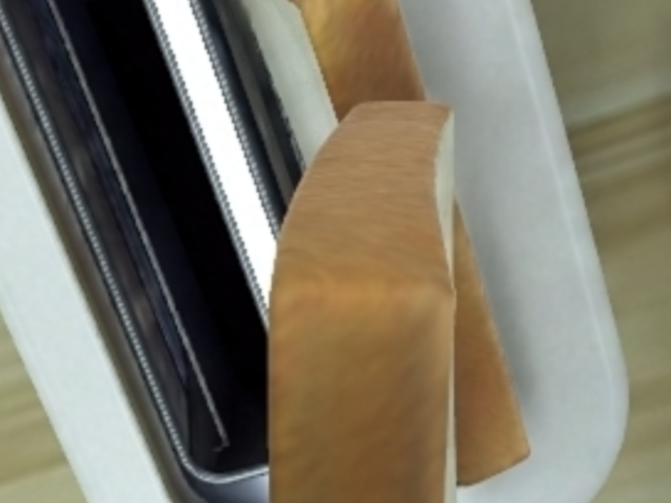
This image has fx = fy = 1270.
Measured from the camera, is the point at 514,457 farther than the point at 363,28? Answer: yes
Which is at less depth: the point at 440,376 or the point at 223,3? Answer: the point at 440,376
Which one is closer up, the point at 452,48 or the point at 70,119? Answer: the point at 452,48
